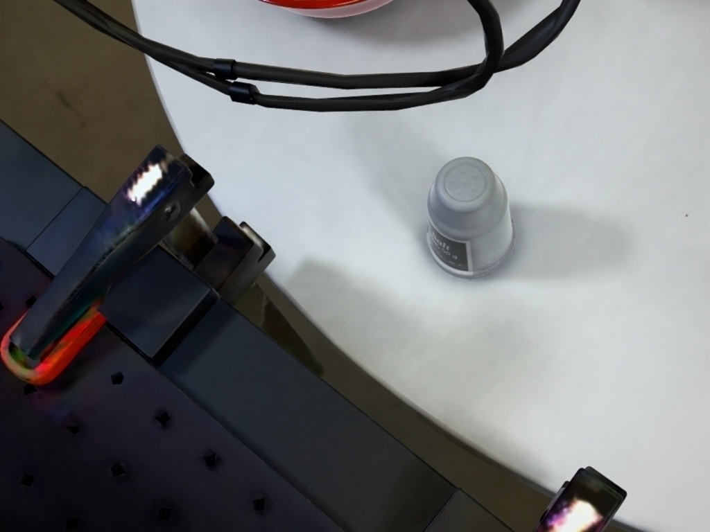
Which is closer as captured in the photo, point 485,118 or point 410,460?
point 410,460

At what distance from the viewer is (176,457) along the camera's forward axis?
1.247 feet

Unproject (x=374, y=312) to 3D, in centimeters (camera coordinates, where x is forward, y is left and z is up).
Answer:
(52.1, -1.0, -2.4)

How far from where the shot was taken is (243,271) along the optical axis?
46.5cm

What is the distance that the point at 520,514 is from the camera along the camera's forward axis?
1.185 metres

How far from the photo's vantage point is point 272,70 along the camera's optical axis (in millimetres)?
334

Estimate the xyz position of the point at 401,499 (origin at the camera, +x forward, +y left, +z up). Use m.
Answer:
(0.374, -0.017, -0.087)

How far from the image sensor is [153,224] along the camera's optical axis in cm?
38.9

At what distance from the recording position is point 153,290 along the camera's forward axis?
0.403 metres

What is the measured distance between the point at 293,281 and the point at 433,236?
0.271ft

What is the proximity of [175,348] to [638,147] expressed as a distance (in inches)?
10.72

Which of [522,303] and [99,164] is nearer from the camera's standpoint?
[522,303]

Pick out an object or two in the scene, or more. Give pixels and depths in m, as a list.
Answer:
- grey container [479,211]: 0.459 m

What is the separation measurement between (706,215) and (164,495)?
30.7 centimetres

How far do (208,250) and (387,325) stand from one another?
0.362 ft

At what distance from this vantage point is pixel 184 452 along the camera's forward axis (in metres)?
0.380

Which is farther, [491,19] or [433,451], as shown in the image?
[433,451]

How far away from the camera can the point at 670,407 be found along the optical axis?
19.01 inches
